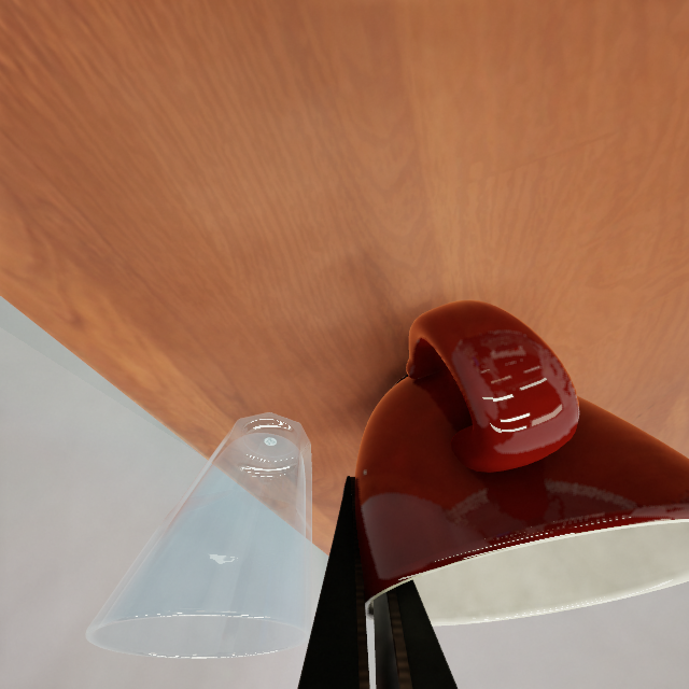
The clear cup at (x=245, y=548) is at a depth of 3.2 in.
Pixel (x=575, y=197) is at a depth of 3.7 in.
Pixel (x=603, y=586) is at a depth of 3.2 in.
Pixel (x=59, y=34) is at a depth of 2.7 in.
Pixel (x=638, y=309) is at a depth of 4.9 in.
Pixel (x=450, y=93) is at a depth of 3.1 in.
